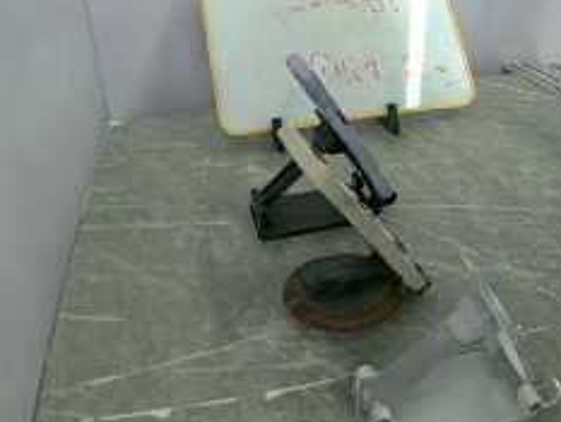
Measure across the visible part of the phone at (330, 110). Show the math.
Actual size ≈ 15.6 cm
Edges: (291, 55), (391, 195)
Size in pixels = √((391 - 291)² + (195 - 55)²) = 172 px
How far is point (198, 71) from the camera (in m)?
0.905
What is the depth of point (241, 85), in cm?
70.5
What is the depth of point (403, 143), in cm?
69.2
